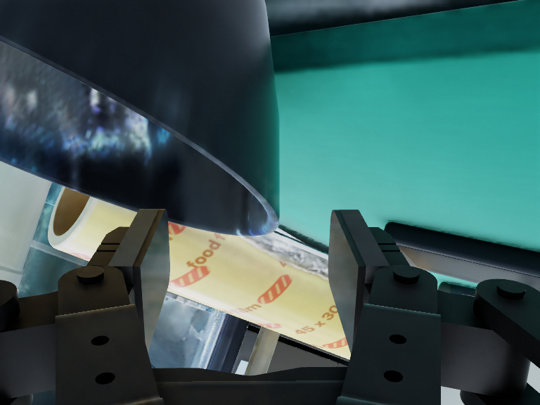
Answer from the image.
How far back from the lens is point (264, 184)?
Answer: 14.2 centimetres
the depth at point (238, 50)?
Answer: 13.7 centimetres
What's the length of the vector from point (471, 297) to point (264, 184)?
Answer: 5.5 centimetres
